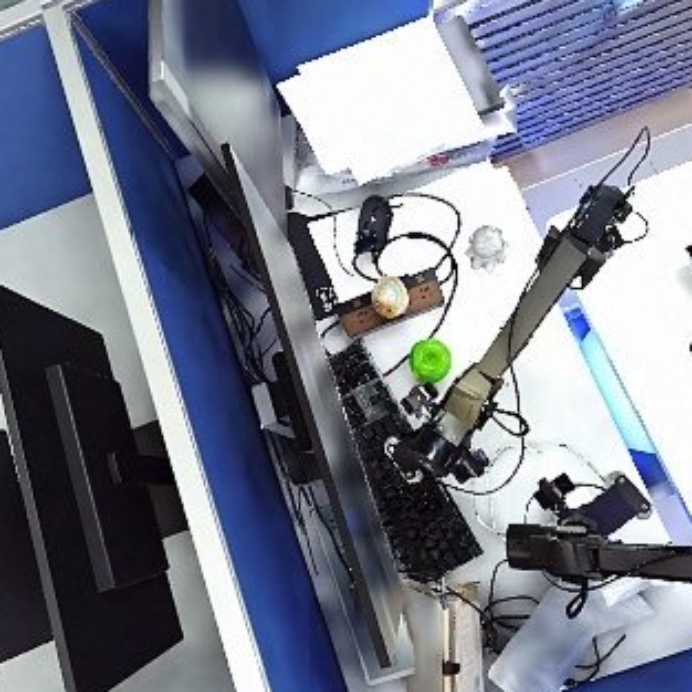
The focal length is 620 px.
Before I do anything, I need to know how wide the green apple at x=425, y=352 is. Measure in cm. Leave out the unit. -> 7.9
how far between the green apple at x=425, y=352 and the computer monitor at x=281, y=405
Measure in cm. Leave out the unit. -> 37.2
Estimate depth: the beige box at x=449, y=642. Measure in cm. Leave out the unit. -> 94.9
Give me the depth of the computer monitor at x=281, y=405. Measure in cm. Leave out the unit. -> 83.2
